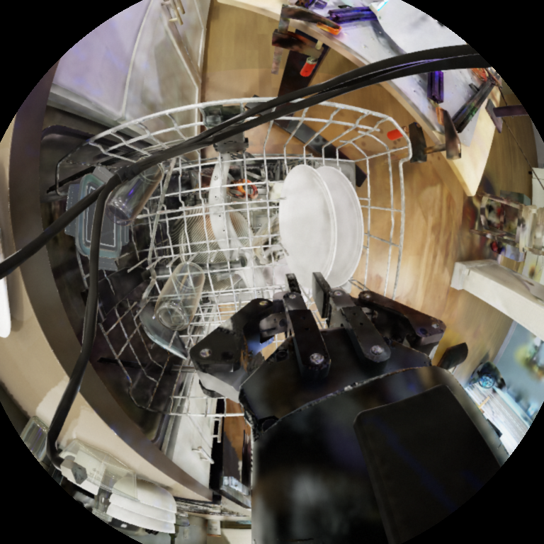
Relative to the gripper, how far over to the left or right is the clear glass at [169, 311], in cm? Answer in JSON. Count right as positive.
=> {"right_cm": -17.4}
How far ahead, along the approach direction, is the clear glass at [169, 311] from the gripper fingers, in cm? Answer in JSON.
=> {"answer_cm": 8.9}
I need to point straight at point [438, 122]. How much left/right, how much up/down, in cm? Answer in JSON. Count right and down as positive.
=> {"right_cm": 28.7, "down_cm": -24.7}
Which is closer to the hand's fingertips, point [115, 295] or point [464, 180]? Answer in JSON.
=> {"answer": "point [115, 295]"}
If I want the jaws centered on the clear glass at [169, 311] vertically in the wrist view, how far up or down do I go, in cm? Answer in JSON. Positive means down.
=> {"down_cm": 8.4}
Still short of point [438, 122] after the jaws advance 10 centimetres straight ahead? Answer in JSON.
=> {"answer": true}
